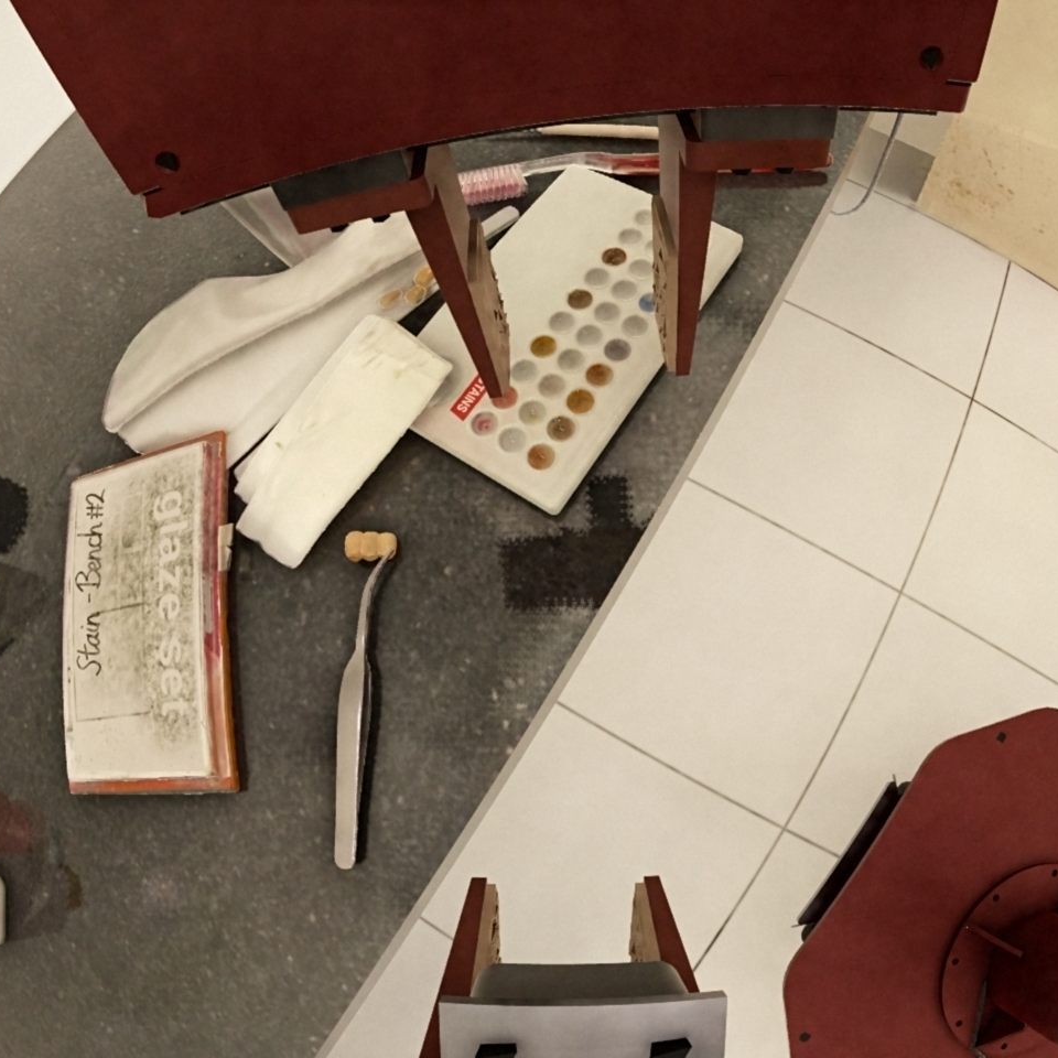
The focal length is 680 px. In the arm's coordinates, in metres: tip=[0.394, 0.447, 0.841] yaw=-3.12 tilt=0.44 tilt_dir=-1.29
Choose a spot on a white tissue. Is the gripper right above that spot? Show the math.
White tissue: at (214, 321)
Spot straight below the gripper: (624, 766)
Gap right in the image ≈ -0.168 m
Gap up in the image ≈ 0.219 m
Image right, in the arm's axes = (cos(yaw), sin(yaw)) = (cos(-3.12), sin(-3.12)) = (-1.000, -0.022)
Image up, in the arm's axes = (-sin(yaw), cos(yaw)) = (0.022, -1.000)
Move = gap right × image right + gap up × image up = -0.168 × (-1.000, -0.022) + 0.219 × (0.022, -1.000) = (0.173, -0.215) m
New position = tip + move = (0.394, 0.447) + (0.173, -0.215) = (0.567, 0.232) m
Length of the move = √(0.173² + (-0.215)²) = 0.276 m
Lined up (within 0.02 m)? 0.276 ≥ 0.02, so no
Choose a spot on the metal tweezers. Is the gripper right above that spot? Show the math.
Metal tweezers: at (355, 726)
Spot straight below the gripper: (624, 766)
Gap right in the image ≈ -0.082 m
Gap up in the image ≈ 0.045 m
Image right, in the arm's axes = (cos(yaw), sin(yaw)) = (cos(-3.12), sin(-3.12)) = (-1.000, -0.022)
Image up, in the arm's axes = (-sin(yaw), cos(yaw)) = (0.022, -1.000)
Move = gap right × image right + gap up × image up = -0.082 × (-1.000, -0.022) + 0.045 × (0.022, -1.000) = (0.083, -0.043) m
New position = tip + move = (0.394, 0.447) + (0.083, -0.043) = (0.477, 0.404) m
Length of the move = √(0.083² + (-0.043)²) = 0.093 m
Lined up (within 0.02 m)? 0.093 ≥ 0.02, so no
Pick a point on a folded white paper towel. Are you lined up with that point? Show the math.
Folded white paper towel: at (387, 401)
Spot straight below the gripper: (624, 766)
Gap right in the image ≈ -0.076 m
Gap up in the image ≈ 0.169 m
Image right, in the arm's axes = (cos(yaw), sin(yaw)) = (cos(-3.12), sin(-3.12)) = (-1.000, -0.022)
Image up, in the arm's axes = (-sin(yaw), cos(yaw)) = (0.022, -1.000)
Move = gap right × image right + gap up × image up = -0.076 × (-1.000, -0.022) + 0.169 × (0.022, -1.000) = (0.080, -0.167) m
New position = tip + move = (0.394, 0.447) + (0.080, -0.167) = (0.474, 0.280) m
Length of the move = √(0.080² + (-0.167)²) = 0.185 m
Lined up (within 0.02 m)? 0.185 ≥ 0.02, so no
